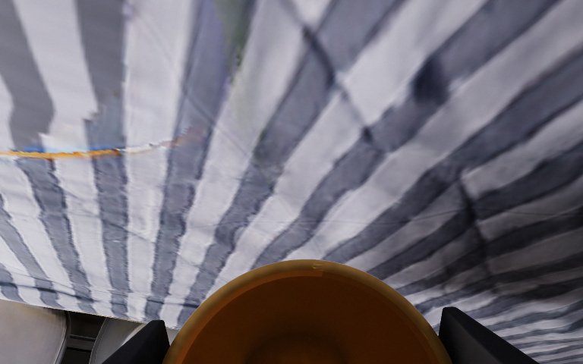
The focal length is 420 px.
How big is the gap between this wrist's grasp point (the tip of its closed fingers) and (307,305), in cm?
2.9

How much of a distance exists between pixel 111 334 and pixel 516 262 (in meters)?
0.303

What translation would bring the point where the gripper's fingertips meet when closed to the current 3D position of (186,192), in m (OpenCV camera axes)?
(-0.037, -0.034, 0.030)

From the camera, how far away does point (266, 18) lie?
0.073 m

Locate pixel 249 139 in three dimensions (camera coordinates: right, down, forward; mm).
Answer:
(-10, -10, 104)

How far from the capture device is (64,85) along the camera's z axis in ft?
0.308

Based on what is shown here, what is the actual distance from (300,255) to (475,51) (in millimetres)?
114

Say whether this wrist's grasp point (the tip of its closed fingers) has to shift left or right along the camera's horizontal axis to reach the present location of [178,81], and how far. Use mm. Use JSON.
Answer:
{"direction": "left", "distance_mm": 27}

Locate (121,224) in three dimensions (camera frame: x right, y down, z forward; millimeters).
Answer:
(-66, 17, 162)

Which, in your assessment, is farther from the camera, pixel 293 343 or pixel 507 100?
pixel 293 343

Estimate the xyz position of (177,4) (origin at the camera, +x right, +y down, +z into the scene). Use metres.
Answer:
(-0.020, -0.031, 0.072)

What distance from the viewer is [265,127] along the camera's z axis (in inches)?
3.92

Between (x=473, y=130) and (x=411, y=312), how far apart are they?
0.046 meters

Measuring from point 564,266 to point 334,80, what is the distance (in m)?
0.114

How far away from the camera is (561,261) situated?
140 millimetres

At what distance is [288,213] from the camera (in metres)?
0.139

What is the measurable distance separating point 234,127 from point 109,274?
15.7 centimetres

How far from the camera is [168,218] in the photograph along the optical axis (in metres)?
0.155

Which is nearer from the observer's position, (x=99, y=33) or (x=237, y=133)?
(x=99, y=33)

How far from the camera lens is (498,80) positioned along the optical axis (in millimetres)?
79

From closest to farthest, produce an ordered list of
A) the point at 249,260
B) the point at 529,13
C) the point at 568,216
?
the point at 529,13
the point at 568,216
the point at 249,260

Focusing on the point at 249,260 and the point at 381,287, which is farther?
the point at 249,260

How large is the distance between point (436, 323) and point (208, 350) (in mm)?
152

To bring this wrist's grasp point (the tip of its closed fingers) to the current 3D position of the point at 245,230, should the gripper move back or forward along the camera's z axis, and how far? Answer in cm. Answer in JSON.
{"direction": "forward", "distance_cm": 5.3}

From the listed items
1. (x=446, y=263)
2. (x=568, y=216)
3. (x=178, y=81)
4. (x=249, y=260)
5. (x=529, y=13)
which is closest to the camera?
(x=529, y=13)

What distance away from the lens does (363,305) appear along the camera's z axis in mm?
117

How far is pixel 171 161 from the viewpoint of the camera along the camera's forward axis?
11.9 cm
